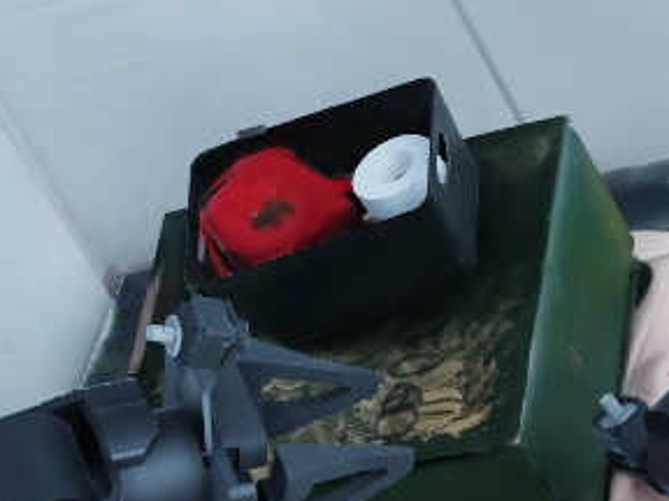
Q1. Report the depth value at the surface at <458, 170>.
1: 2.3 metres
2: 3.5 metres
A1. 1

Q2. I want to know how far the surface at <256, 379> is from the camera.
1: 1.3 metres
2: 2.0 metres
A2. 2

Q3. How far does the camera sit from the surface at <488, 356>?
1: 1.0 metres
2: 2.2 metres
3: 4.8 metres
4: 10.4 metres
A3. 2

